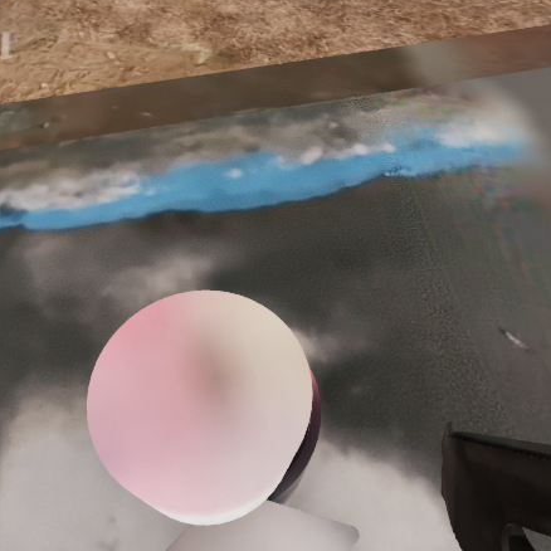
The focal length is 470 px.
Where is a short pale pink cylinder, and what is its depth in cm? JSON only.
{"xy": [227, 384], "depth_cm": 11.1}
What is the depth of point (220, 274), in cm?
20.6
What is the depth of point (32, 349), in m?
0.183
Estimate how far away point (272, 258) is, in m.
0.211
